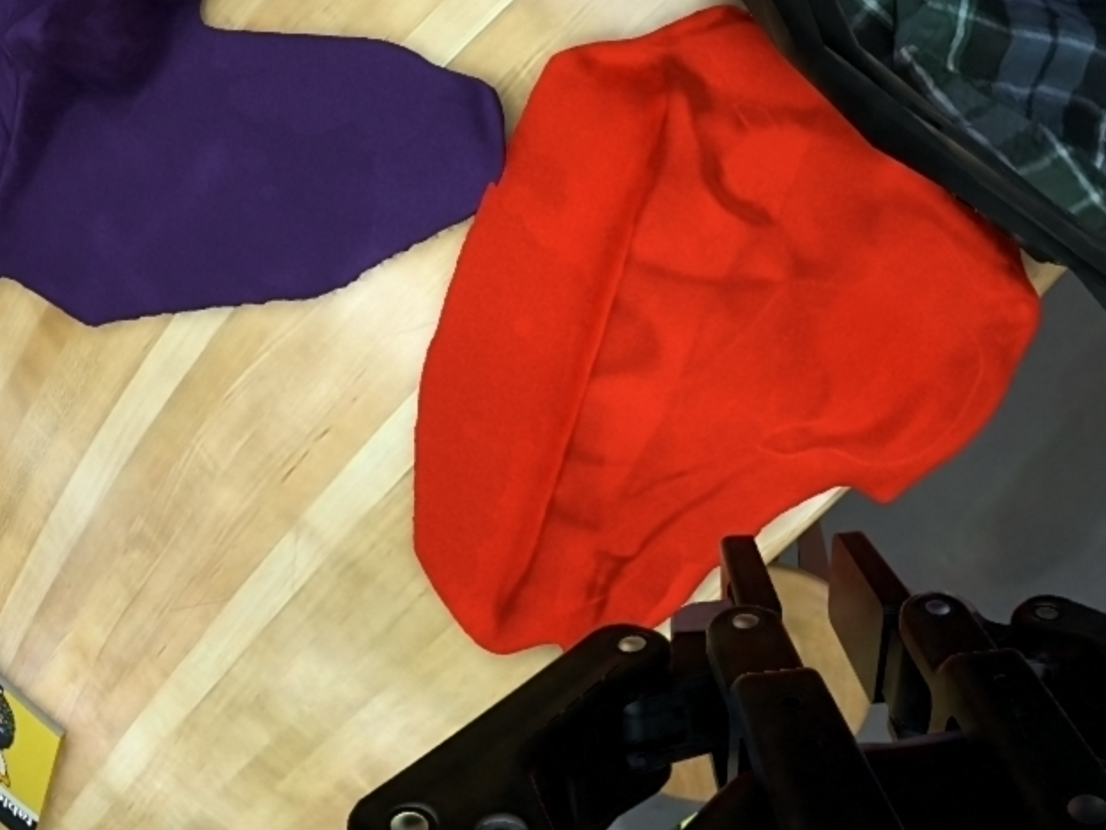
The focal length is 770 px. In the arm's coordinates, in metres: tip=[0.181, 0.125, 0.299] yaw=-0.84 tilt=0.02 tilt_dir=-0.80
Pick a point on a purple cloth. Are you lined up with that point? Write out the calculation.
Purple cloth: at (206, 190)
Where the gripper would land: (698, 385)
Offset right in the picture: about -0.258 m
Offset up in the picture: about 0.111 m
Picture right, in the arm's axes = (cos(yaw), sin(yaw)) = (cos(-0.84), sin(-0.84)) = (0.667, -0.745)
Picture up, in the arm's axes = (-sin(yaw), cos(yaw)) = (0.745, 0.667)
Move = offset right * picture right + offset up * picture up = -0.258 * (0.667, -0.745) + 0.111 * (0.745, 0.667) = (-0.089, 0.266) m
Target = tip + move = (0.181, 0.125) + (-0.089, 0.266) = (0.092, 0.391) m
Distance to move = sqrt((-0.089)^2 + 0.266^2) = 0.280 m
Lined up (within 0.02 m)? 0.280 >= 0.02, so no
